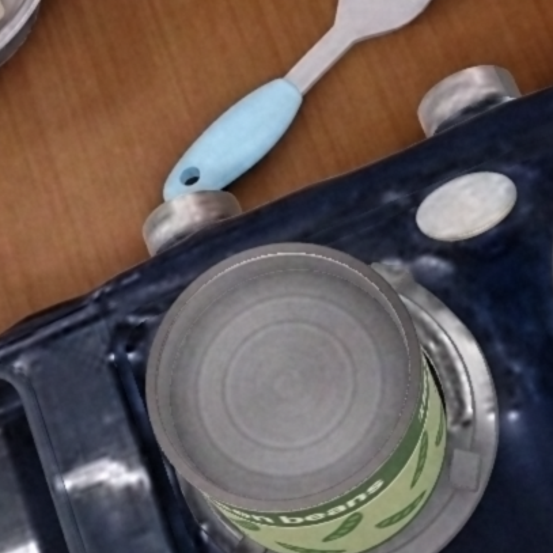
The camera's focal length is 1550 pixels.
Distance, the point at <391, 97> to the white slotted spatula located at <252, 122>?
Answer: 44 millimeters
In this image, is the white slotted spatula located at <252, 122> over 230 millimeters away from the camera? True or false?
Answer: True
Depth order question: does the point at <391, 97> come after the point at <458, 359> going away from the camera? True or false?
Answer: True
The point at <355, 546> is how far from the camera?
Answer: 376 millimeters
How far does the camera sit from the point at <83, 209>?
Answer: 490 millimeters
I need the depth offset of the point at <235, 80> relative to the point at <269, 550>, please.
Answer: 99 millimeters
Compute the depth of the point at <137, 226> in camera coordinates.
Answer: 484 millimeters
